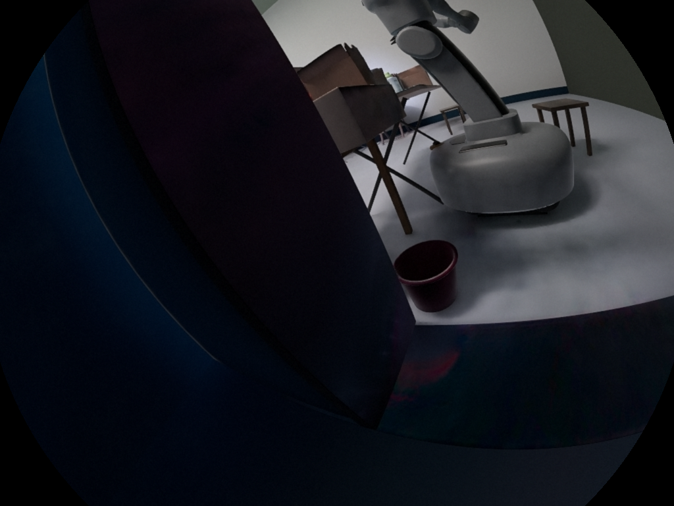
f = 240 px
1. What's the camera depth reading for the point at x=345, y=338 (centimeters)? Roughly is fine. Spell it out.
Thirty-six centimetres.
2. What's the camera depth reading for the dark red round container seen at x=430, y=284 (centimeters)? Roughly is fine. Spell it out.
Fifty-three centimetres.
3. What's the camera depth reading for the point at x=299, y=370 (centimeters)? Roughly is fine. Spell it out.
Thirty-one centimetres.
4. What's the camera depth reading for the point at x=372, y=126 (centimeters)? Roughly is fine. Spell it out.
Forty-nine centimetres.
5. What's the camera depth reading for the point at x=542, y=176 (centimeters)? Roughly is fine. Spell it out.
Fifty-two centimetres.
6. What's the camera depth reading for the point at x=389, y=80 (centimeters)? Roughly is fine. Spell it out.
One hundred twenty-five centimetres.
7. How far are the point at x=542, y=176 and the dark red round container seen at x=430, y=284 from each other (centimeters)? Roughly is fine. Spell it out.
Forty-nine centimetres.
